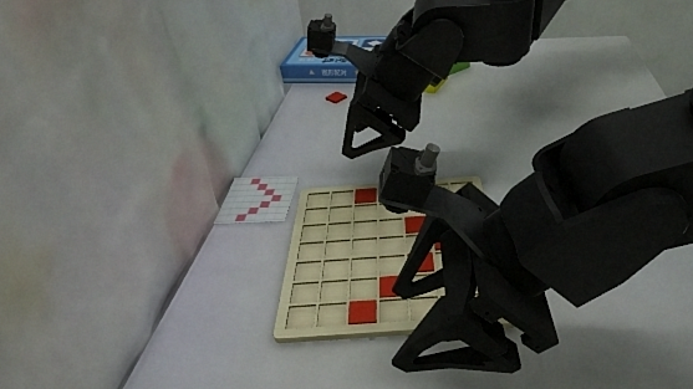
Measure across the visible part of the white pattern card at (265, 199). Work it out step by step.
True span ≈ 8.7 cm
Opposite edges: (224, 201), (292, 198)
Span in pixels = √((292 − 224)² + (201 − 198)²) = 68 px
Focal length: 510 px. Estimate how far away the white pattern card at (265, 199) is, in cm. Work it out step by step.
Depth = focal length × true span ÷ span in pixels = 510 × 8.7 ÷ 68 = 65.2 cm
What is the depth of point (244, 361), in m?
0.457
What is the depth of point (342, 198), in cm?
62.1
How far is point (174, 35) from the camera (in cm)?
57.4
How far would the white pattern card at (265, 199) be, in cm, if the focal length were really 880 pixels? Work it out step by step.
Depth = focal length × true span ÷ span in pixels = 880 × 8.7 ÷ 68 = 112.6 cm
